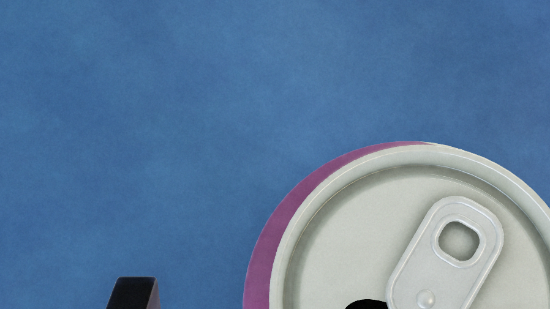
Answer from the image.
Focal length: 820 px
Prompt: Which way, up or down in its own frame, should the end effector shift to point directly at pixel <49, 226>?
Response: down

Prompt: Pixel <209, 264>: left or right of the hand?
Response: left

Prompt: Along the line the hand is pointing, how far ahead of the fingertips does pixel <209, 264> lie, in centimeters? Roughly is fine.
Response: roughly 7 cm

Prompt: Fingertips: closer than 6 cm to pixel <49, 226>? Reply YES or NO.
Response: NO

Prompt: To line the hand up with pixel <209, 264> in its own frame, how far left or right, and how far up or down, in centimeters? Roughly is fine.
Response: left: 5 cm and down: 5 cm

